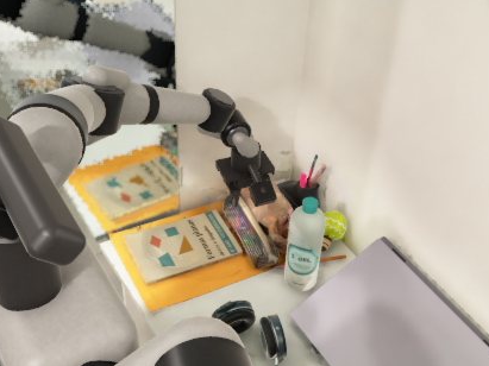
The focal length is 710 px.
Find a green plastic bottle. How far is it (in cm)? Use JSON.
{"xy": [302, 243], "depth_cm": 132.2}
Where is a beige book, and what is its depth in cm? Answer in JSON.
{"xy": [198, 235], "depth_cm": 147.3}
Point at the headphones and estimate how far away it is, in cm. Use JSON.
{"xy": [276, 349], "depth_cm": 123.7}
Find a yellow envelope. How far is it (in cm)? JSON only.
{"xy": [200, 286], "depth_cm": 138.9}
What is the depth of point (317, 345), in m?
1.296
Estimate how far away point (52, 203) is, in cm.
56.6
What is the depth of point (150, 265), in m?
1.396
